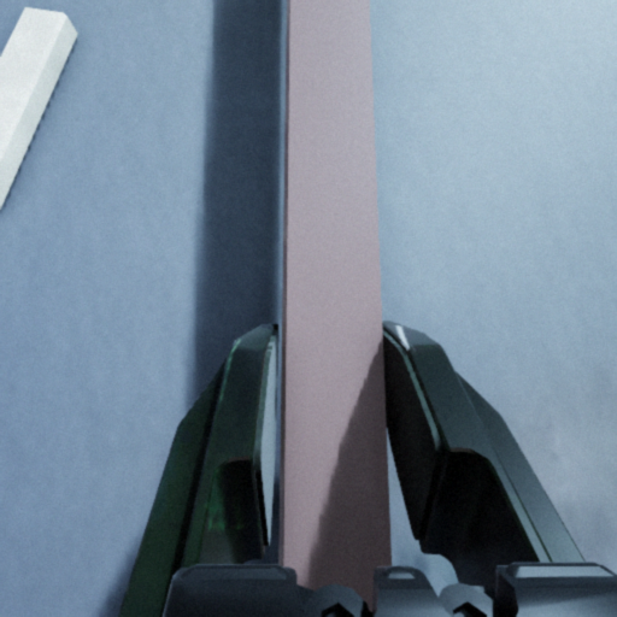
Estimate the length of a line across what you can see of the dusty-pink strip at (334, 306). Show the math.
Physical span ~ 2.5 cm
Edges: (281, 306), (382, 306)
Apparent span = 382 - 281 = 101 px
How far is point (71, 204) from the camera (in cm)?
16.0
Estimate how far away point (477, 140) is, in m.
0.168
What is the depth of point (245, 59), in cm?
18.0
